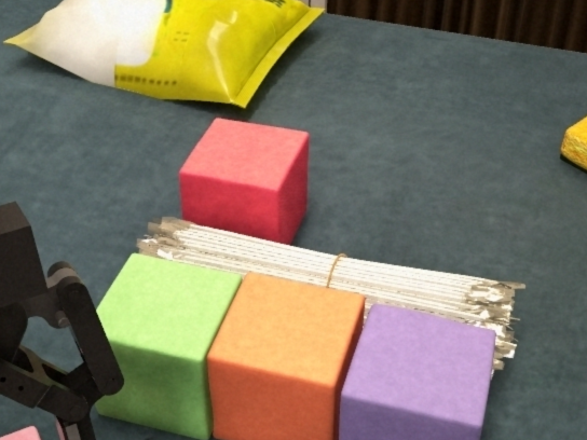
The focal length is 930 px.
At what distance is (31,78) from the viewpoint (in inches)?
33.12

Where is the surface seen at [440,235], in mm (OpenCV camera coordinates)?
(106, 11, 672)

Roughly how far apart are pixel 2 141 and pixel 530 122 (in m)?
0.441

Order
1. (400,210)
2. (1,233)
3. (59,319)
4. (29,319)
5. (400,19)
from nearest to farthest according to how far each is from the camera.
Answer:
(1,233) → (59,319) → (29,319) → (400,210) → (400,19)

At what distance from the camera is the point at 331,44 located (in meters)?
0.889

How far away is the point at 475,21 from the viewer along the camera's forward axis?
1.235 meters

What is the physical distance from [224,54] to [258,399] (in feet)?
1.241

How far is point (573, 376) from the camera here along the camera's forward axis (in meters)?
0.571

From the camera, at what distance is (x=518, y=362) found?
57.9cm

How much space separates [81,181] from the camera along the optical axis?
0.720 m

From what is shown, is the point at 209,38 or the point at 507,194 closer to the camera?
the point at 507,194

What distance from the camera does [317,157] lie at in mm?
746

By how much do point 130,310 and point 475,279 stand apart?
0.212 meters

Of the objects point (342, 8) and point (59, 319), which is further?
point (342, 8)

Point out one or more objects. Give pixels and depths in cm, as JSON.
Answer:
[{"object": "yellow white bag", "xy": [230, 51], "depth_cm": 79.2}]

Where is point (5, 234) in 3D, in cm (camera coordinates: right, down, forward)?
(-9.2, 0.5, 29.5)

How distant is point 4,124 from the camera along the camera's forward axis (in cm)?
78.2
